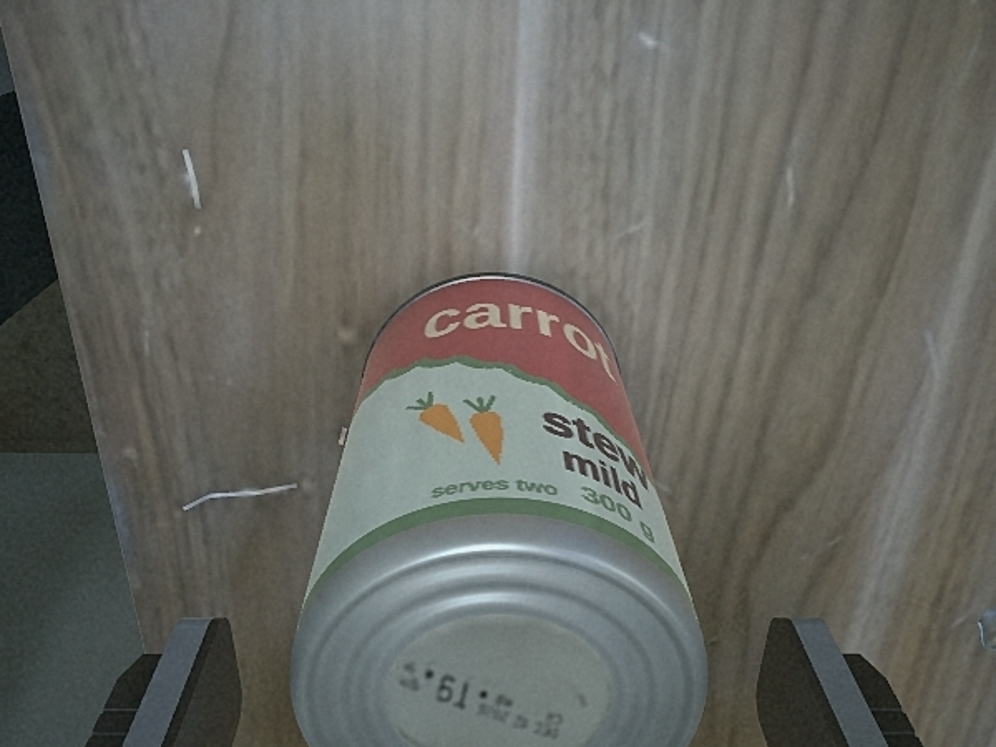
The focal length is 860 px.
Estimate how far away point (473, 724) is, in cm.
13.4
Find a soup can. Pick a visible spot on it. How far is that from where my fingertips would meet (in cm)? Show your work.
Where the fingertips would meet: at (498, 631), depth ≈ 14.4 cm
Soup can: at (467, 545), depth ≈ 11.6 cm
Ahead = object depth − fingertip depth = 11.6 − 14.4 = -2.8 cm
Right of the fingertips ≈ -0.5 cm
Down from the fingertips ≈ -1.9 cm
Straight-line distance = √(ahead² + right² + down²) = √((-2.8)² + (-0.5)² + (-1.9)²) = 3.4 cm
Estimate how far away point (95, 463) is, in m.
1.23
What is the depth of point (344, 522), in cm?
13.6
